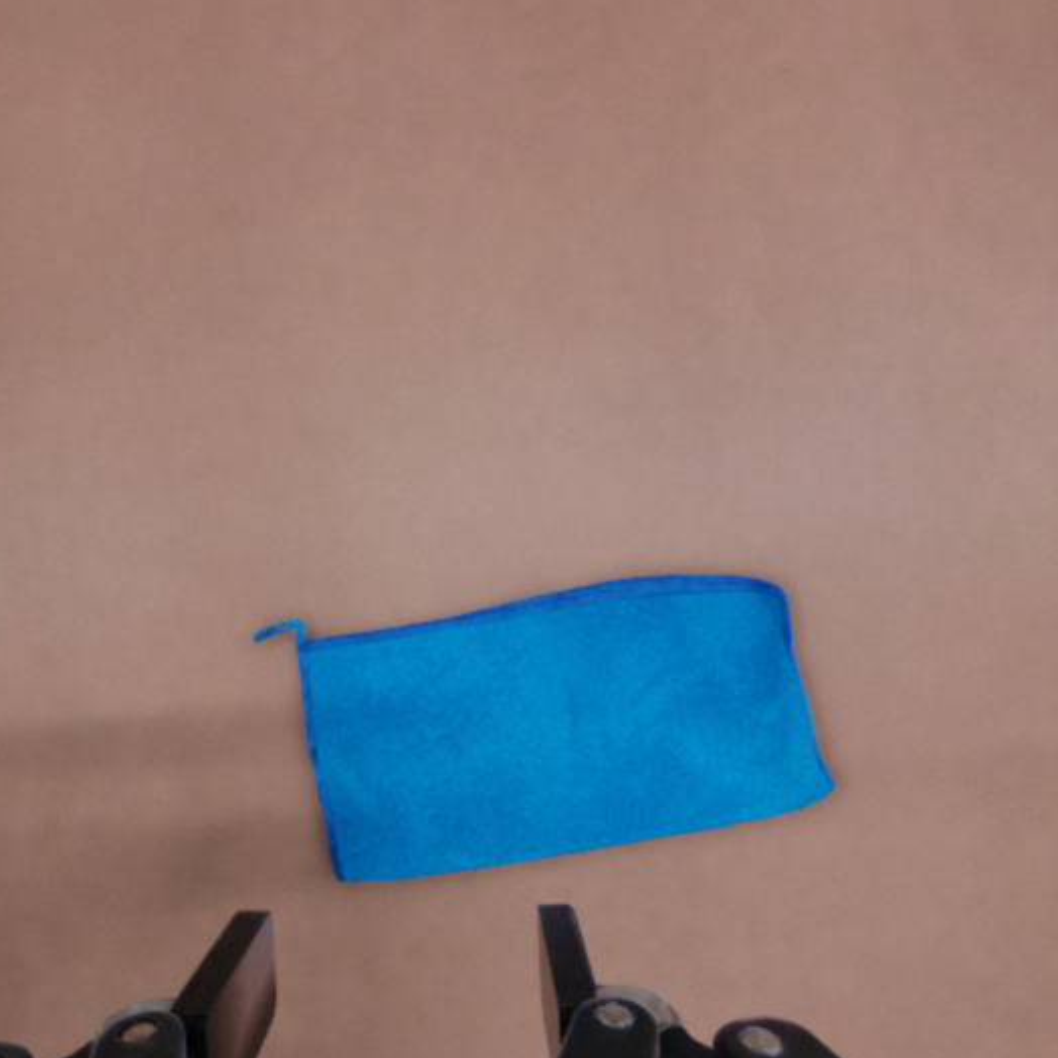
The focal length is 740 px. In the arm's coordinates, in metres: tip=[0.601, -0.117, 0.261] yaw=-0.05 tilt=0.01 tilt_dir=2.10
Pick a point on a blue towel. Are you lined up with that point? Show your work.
Blue towel: at (469, 695)
Where the gripper would land: (449, 716)
Gap right in the picture ≈ 0.012 m
Gap up in the picture ≈ 0.012 m
Picture right, in the arm's axes = (cos(yaw), sin(yaw)) = (cos(-0.05), sin(-0.05)) = (0.999, -0.050)
Picture up, in the arm's axes = (-sin(yaw), cos(yaw)) = (0.050, 0.999)
Move = gap right · picture right + gap up · picture up = 0.012 · (0.999, -0.050) + 0.012 · (0.050, 0.999) = (0.013, 0.011) m
Goal = tip + move = (0.601, -0.117) + (0.013, 0.011) = (0.614, -0.106) m
Length of the move = √(0.013² + 0.011²) = 0.017 m
Lined up (within 0.02 m)? 0.017 < 0.02, so yes
